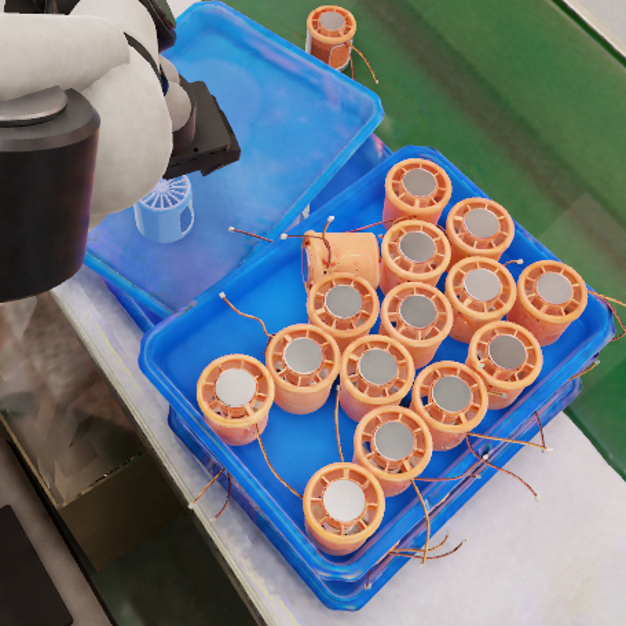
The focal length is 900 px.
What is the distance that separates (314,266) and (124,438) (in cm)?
60.8

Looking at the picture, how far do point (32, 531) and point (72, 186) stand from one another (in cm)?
111.6

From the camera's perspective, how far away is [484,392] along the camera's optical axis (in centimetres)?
67.8

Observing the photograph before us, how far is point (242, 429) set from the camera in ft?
2.20

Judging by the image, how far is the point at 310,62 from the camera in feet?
3.10

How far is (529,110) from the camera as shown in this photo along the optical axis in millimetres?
1068

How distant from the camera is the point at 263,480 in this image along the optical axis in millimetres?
694

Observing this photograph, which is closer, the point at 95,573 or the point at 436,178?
the point at 436,178

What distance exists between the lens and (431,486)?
68.5 cm

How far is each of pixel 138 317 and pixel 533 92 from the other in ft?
1.83

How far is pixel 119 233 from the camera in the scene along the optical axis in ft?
2.84

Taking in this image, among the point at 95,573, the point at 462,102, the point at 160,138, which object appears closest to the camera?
the point at 160,138

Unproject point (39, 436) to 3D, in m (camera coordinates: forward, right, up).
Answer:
(1.227, -0.369, -0.166)

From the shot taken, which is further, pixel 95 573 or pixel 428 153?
pixel 95 573

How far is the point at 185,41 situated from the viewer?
97.6cm

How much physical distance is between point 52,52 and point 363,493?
15.81 inches

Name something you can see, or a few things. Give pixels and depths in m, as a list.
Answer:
- clear housing [150, 224]: 0.839 m

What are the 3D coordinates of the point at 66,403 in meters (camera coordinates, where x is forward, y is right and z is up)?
(1.246, -0.338, -0.124)
